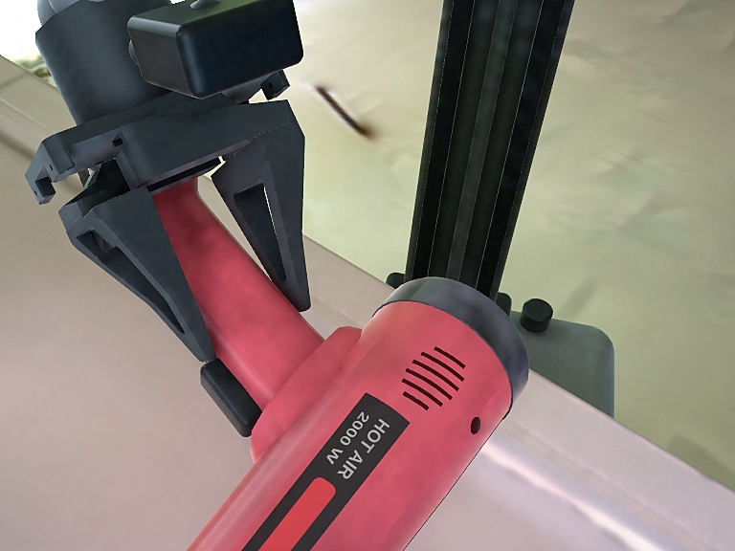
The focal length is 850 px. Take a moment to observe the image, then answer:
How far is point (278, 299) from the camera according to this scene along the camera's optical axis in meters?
0.363

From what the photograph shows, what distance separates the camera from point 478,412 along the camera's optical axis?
1.097 ft

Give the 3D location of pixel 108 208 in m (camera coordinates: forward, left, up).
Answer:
(0.307, 0.093, 0.024)

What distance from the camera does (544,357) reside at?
1.101 metres

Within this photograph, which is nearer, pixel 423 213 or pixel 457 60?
pixel 457 60

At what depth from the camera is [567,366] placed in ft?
3.585

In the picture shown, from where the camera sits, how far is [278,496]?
0.291m

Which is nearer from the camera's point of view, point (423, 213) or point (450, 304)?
point (450, 304)

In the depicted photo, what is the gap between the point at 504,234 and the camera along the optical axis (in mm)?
826

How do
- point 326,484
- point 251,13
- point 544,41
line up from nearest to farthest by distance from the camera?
1. point 251,13
2. point 326,484
3. point 544,41

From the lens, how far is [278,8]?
26.4 cm

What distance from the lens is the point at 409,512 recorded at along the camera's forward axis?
12.11 inches

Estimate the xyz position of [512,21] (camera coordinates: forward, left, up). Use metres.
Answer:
(0.670, -0.114, 0.200)

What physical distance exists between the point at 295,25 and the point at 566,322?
93.9 cm

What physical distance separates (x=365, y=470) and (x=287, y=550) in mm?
39

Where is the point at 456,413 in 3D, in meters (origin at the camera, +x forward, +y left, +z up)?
(0.326, -0.034, -0.053)

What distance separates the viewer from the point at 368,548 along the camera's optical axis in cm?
29.4

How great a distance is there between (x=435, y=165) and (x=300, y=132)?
445 millimetres

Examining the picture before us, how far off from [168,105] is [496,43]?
41.9 cm

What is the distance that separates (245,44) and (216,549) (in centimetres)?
16.3

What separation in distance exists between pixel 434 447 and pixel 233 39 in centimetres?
16.2

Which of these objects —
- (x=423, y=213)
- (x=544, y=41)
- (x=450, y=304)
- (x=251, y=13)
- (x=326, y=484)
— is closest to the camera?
(x=251, y=13)

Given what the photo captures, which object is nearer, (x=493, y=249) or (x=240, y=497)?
(x=240, y=497)
